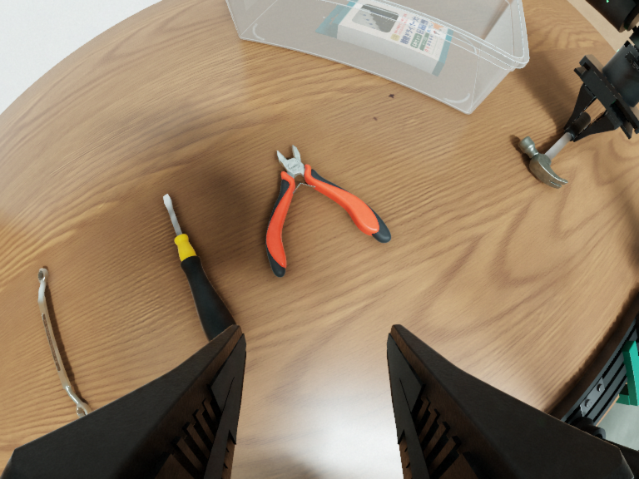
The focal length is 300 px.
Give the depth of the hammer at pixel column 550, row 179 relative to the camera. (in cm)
24.0 cm from the camera.
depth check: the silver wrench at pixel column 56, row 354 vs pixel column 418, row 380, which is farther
I think the silver wrench at pixel column 56, row 354.
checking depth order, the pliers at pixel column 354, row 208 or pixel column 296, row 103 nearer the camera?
Closer: the pliers at pixel column 354, row 208
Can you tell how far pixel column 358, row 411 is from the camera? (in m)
That's 0.205 m.
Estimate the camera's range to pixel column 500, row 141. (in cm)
26.5 cm.
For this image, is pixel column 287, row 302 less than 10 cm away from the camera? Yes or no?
no
